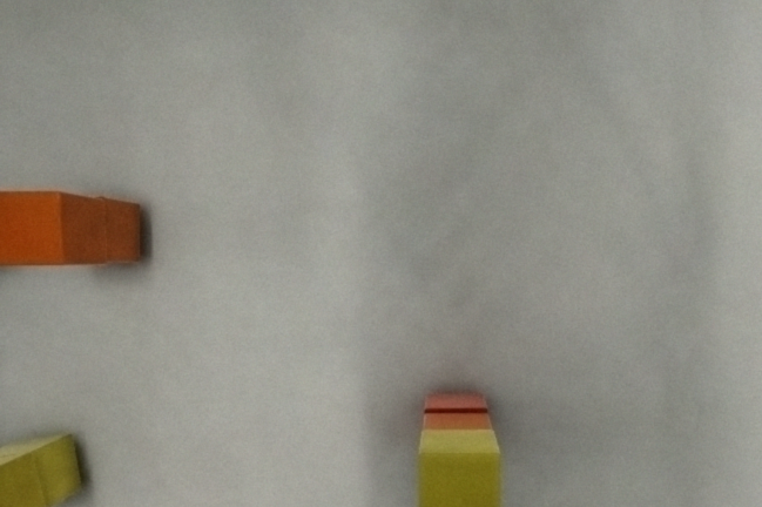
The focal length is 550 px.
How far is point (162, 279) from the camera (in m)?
0.245
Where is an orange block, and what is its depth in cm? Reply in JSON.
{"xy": [115, 221], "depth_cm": 22.4}
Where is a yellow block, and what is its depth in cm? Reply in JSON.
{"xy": [54, 450], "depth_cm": 23.6}
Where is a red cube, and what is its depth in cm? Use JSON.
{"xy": [459, 405], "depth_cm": 22.8}
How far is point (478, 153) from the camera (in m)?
0.243
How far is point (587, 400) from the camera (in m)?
0.250
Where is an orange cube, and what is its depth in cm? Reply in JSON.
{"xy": [24, 229], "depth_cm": 19.2}
